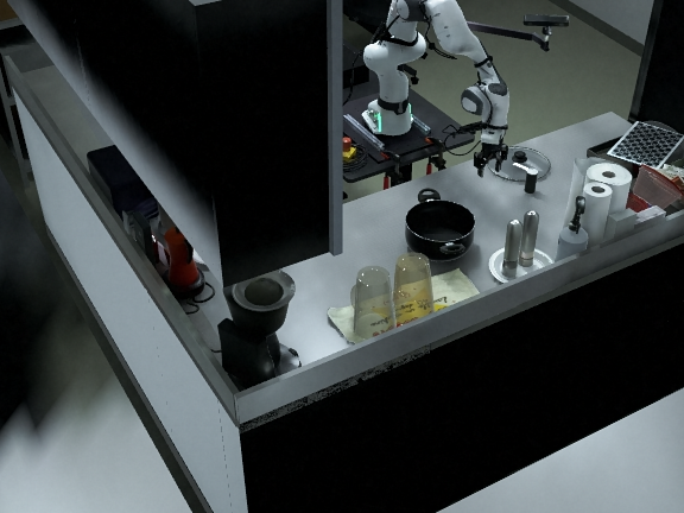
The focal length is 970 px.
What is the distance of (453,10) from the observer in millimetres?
3300

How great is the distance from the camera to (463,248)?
3.229 m

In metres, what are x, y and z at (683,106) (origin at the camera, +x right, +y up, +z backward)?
(1.332, 0.586, -3.825)

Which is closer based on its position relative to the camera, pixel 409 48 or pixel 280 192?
pixel 280 192

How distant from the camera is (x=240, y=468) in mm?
2947

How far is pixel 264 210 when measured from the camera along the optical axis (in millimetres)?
2400

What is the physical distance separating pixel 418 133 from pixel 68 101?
156.4 cm

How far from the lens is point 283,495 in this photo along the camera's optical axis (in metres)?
3.097

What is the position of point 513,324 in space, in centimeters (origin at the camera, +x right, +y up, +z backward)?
(57.0, -22.7, -324.0)

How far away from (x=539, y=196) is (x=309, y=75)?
1.632 metres

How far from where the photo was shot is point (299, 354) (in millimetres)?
2994

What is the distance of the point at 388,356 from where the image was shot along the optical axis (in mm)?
2964

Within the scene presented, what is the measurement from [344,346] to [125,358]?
1472 millimetres

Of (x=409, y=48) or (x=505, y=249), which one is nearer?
(x=505, y=249)

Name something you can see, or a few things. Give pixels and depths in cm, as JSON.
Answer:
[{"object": "tilted container", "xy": [663, 194], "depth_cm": 340.9}, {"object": "checkered calibration board", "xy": [635, 151], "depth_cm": 370.7}, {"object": "black cooking pot", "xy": [453, 225], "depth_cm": 348.6}]

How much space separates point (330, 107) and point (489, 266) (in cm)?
118.2

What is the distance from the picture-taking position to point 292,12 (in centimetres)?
212.9

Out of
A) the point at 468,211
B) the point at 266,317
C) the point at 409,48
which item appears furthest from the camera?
the point at 409,48
